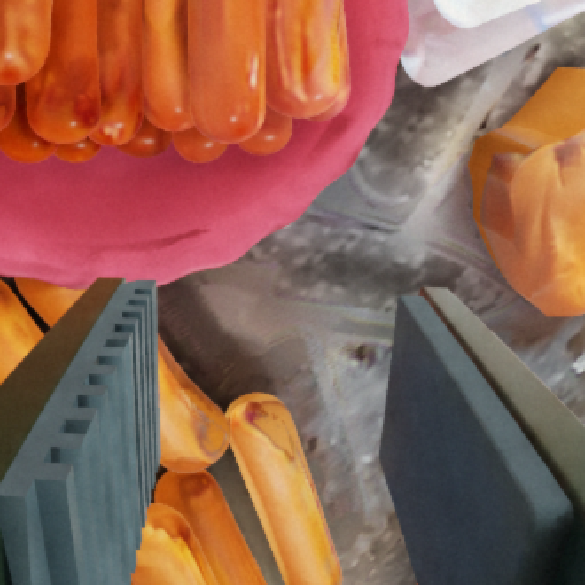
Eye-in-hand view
Which sits closer to the camera, the sausage at x=218, y=80 or the spot at pixel x=389, y=71, in this frame? Tell me briefly. -> The sausage at x=218, y=80, I think.
Please report the distance between the lens and the spot at pixel x=160, y=525. [mm] Tell me briefly. -> Maybe 251 mm.
what is distance between the spot at pixel x=536, y=142 and the spot at pixel x=139, y=555
[mm] Answer in a sentence. -> I'd say 234 mm.
Does the spot at pixel x=66, y=190 or the spot at pixel x=497, y=538 sit farther from the camera? Answer in a sentence. -> The more distant is the spot at pixel x=66, y=190.
Give me the range from the camera to the spot at pixel x=192, y=142. [mm] Answer in a sentence. -> That's 244 mm.
i need the depth for the spot at pixel x=536, y=142
[mm] Answer in a sentence. -> I'd estimate 282 mm.
I'd like the distance from the camera to the spot at pixel x=139, y=555. [mm] Tell me briefly. -> Estimated at 246 mm.
